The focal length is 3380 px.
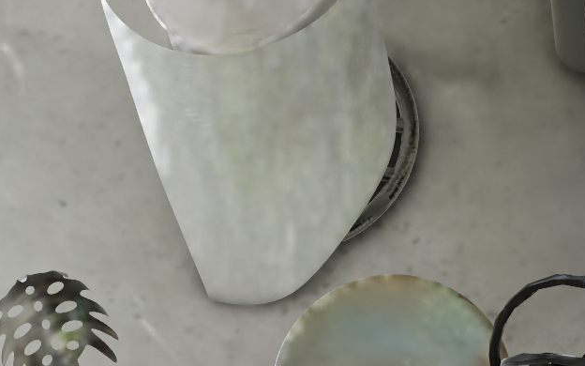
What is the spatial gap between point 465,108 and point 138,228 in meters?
0.200

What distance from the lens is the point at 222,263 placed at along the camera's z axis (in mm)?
1881

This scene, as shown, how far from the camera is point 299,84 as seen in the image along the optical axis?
1708mm

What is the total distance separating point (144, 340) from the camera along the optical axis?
6.282ft

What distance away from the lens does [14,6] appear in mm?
1989

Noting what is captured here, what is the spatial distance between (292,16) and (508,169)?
30.3cm

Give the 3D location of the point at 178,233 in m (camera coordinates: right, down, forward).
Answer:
(-0.065, 0.029, 1.932)

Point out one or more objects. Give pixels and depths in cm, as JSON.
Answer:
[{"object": "white paper towel roll", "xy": [295, 78], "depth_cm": 170.0}, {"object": "paper towel holder", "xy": [404, 102], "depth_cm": 192.9}]

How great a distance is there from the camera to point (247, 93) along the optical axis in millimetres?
1700

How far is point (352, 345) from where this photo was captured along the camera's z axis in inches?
65.73

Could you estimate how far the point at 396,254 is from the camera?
191.3 cm

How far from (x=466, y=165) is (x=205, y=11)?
1.016ft

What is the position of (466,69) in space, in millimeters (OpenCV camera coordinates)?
(100, -65, 1942)

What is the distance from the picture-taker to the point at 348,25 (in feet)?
5.556

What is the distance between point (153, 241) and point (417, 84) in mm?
177
